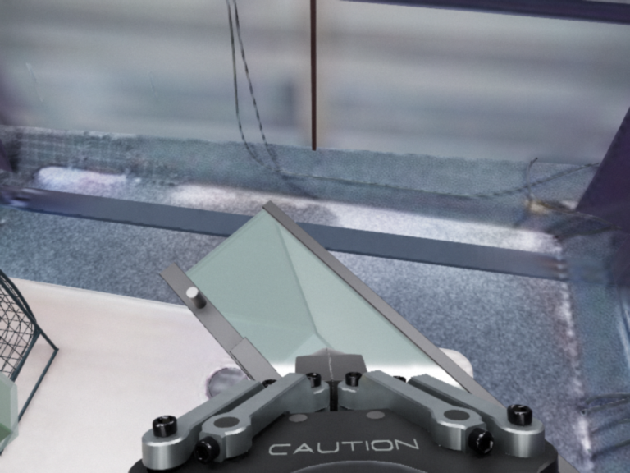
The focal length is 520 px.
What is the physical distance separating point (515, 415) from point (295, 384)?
2.23 inches

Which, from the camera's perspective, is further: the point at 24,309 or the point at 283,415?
the point at 24,309

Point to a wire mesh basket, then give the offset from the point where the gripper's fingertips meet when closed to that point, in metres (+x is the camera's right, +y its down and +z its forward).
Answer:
(20, 366), offset (-0.288, 0.074, 0.273)

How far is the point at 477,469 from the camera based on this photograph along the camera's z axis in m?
0.106

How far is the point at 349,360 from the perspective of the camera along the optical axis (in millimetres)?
187

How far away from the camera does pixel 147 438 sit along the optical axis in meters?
0.111

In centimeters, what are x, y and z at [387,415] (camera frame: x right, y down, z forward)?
(1.9, 4.6, 13.4)

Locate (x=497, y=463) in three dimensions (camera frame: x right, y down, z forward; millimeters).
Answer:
(38, 47, 108)

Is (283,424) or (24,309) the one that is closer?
(283,424)

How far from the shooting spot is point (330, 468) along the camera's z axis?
8.6 centimetres

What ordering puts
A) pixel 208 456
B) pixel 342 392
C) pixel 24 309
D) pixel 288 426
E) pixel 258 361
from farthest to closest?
pixel 24 309, pixel 258 361, pixel 342 392, pixel 288 426, pixel 208 456

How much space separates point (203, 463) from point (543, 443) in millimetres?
72

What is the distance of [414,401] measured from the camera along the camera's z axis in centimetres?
12.8

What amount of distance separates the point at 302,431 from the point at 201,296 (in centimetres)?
13.8

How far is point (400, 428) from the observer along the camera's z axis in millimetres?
126

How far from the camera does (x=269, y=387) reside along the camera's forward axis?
13.9cm

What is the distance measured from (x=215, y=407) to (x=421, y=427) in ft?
0.164

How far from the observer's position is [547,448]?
113 mm
